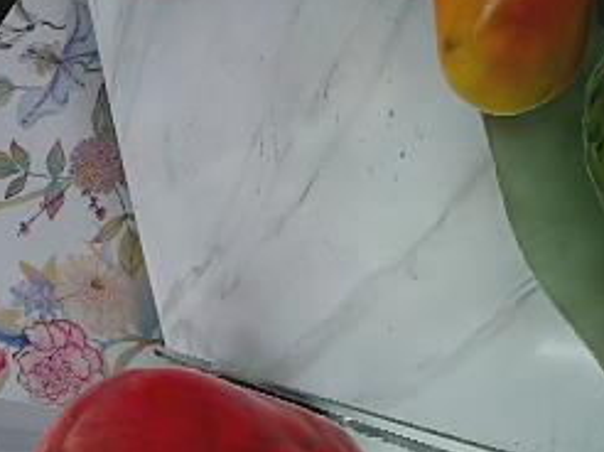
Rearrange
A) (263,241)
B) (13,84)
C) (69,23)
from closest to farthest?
1. (263,241)
2. (13,84)
3. (69,23)

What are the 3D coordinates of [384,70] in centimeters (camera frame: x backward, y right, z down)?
(-28.5, 4.9, -8.9)

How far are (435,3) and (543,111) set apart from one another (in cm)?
5.9

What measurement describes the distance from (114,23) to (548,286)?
0.62 meters

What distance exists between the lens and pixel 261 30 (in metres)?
0.37

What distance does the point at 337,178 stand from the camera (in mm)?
337

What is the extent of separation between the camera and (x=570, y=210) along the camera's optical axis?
17.0 centimetres

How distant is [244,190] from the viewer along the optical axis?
1.430ft

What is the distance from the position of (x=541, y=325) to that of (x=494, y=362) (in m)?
0.04

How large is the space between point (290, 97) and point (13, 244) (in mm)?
502

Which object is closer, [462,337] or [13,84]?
[462,337]

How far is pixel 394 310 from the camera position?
0.32 m

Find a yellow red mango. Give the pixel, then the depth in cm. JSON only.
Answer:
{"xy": [511, 6], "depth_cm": 11.6}

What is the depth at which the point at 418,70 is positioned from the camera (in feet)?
0.87

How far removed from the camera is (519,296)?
0.24m

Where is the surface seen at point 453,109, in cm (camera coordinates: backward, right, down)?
(-25.4, 7.9, -6.0)

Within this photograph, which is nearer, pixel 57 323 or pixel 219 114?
pixel 219 114

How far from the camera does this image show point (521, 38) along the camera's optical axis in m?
0.12
